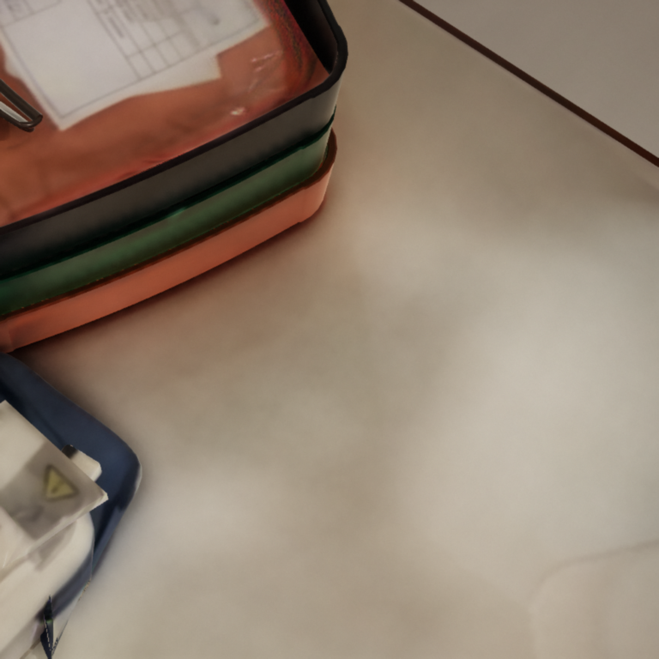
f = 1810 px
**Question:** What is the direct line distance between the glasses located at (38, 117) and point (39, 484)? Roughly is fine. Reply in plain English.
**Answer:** About 0.14 m, straight-line.

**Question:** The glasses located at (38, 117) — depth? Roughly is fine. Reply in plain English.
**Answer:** I'd say 0.69 m.

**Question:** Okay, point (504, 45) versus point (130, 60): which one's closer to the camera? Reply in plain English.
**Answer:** That's point (130, 60).

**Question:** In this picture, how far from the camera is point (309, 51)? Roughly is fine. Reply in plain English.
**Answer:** It's roughly 0.70 m from the lens.

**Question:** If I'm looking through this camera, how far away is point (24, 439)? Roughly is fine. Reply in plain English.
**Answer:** It's 0.68 m away.

